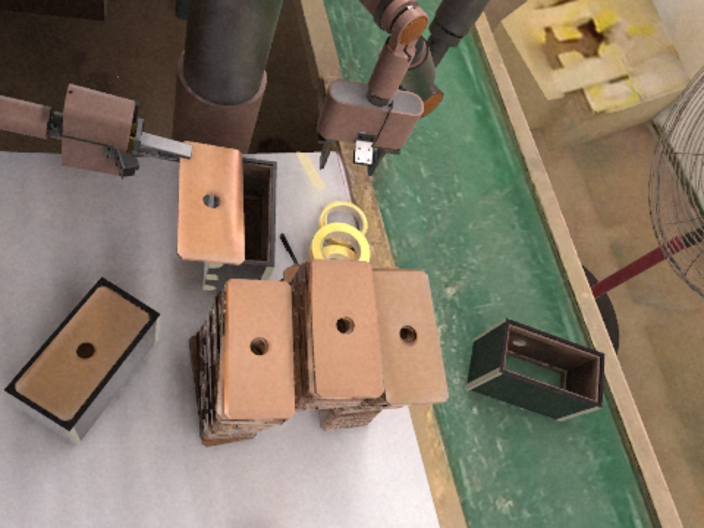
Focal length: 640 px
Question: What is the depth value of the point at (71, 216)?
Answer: 1148 millimetres.

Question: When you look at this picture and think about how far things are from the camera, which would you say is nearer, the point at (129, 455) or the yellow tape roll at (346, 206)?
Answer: The point at (129, 455).

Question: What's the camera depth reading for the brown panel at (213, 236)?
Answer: 880 millimetres.

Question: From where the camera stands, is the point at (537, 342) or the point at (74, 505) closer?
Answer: The point at (74, 505).

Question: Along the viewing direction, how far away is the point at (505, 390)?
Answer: 1210 millimetres.

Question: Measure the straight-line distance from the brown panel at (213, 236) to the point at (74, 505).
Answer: 476 millimetres.

